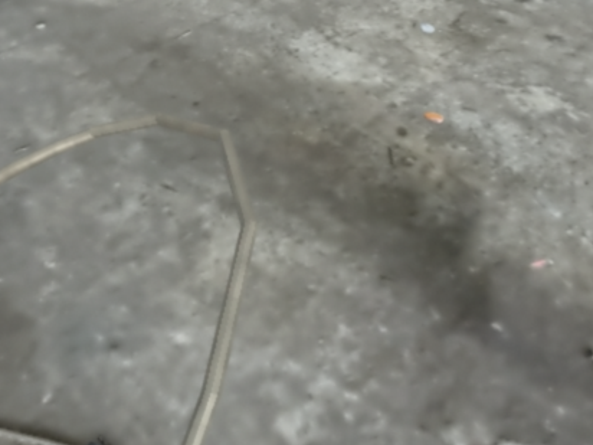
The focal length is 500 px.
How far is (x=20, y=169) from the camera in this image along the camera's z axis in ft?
0.670

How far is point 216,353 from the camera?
143mm

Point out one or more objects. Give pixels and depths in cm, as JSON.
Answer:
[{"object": "thin beige cord", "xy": [235, 291], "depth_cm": 15.3}]

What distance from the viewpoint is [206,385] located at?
138 millimetres

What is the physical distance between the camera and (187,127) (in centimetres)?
20.4
